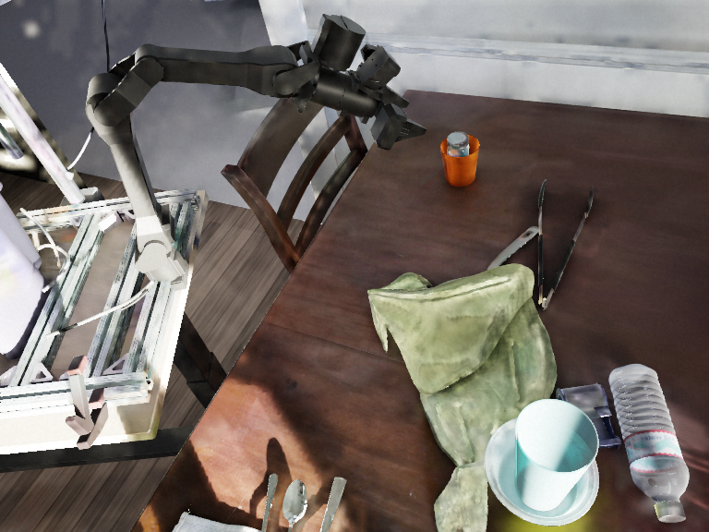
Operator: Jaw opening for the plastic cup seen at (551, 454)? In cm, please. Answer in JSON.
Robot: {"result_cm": 8.9}
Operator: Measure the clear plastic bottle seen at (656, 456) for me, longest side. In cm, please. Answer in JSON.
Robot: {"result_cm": 17.2}
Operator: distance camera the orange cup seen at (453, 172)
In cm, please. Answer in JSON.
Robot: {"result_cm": 108.3}
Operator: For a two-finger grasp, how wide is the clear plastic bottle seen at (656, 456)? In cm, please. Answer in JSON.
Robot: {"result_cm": 6.3}
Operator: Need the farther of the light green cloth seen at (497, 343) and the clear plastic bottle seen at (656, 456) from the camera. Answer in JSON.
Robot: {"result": "light green cloth"}
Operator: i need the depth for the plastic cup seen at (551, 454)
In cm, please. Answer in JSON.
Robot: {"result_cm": 69.2}
